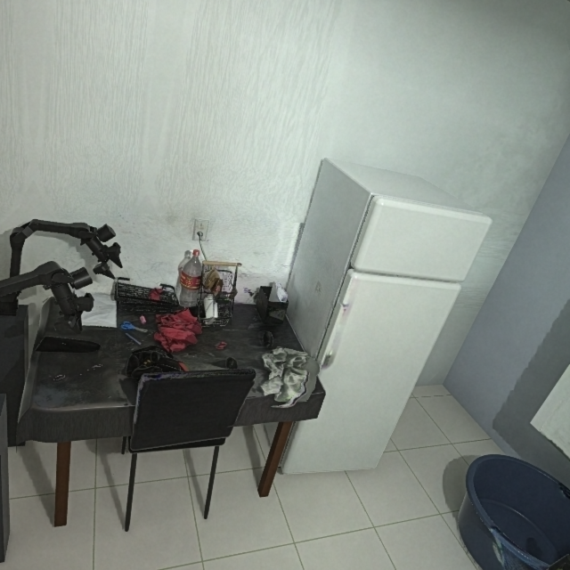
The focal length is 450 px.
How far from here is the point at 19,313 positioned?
207.8 cm

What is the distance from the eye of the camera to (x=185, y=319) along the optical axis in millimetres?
2283

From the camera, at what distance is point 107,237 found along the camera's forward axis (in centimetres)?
202.2

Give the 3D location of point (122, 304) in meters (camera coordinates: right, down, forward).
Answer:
(-0.819, 0.097, 2.279)

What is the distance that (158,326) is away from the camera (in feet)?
7.052

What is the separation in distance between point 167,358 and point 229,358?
294 mm

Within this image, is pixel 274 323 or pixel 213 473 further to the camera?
pixel 274 323

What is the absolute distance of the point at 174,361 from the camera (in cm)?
196.0

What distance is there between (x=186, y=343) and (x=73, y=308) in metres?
0.666

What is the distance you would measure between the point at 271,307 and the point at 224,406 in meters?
0.754

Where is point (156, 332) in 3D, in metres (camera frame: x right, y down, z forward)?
(-0.621, 0.230, 2.180)

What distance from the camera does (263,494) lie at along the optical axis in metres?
2.412

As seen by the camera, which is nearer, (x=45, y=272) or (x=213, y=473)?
(x=45, y=272)

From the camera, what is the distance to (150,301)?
7.770 feet

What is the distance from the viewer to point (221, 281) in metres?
2.304

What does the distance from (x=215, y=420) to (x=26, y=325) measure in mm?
1022

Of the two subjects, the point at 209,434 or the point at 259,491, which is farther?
the point at 259,491

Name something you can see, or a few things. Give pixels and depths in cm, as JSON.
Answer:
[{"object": "black box", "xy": [272, 311], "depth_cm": 249.3}, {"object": "flat black fabric", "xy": [48, 344], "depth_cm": 193.1}, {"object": "black chair", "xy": [199, 403], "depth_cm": 176.9}, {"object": "grey green cloth", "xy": [294, 380], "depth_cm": 203.6}, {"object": "black slotted rack", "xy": [116, 298], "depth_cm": 227.8}, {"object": "clear plastic bottle", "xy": [188, 273], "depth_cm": 233.8}]
